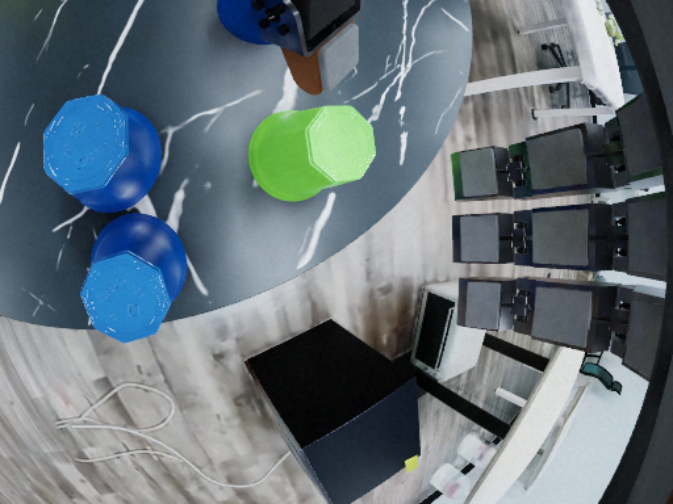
The picture puts the green plastic cup at pixel [330, 150] at a depth of 16.4 centimetres.
Between the surface at [484, 202] and the blue plastic cup at pixel [126, 295], the more distant from the lens is the surface at [484, 202].
The estimated depth of the surface at [435, 88] from the camera is 29.9 centimetres.
The real-world distance between the blue plastic cup at pixel [126, 295] and the green plastic cup at pixel [330, 150] is approximately 13.3 centimetres.
For the surface at [443, 319] versus the surface at [593, 225], closer to the camera is the surface at [593, 225].
